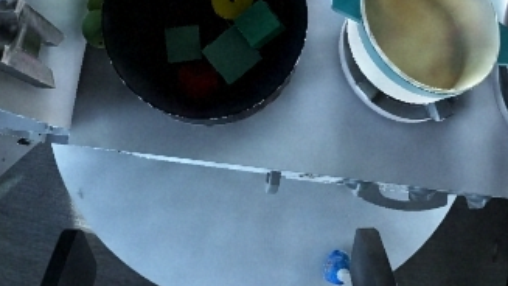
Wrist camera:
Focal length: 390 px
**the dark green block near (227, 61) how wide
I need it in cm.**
3.7 cm

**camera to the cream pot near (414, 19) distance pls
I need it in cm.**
31.6 cm

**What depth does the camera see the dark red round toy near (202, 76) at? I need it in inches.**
13.7 in

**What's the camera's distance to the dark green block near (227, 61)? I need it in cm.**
34.0 cm

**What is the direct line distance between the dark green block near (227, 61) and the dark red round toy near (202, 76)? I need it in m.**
0.027 m

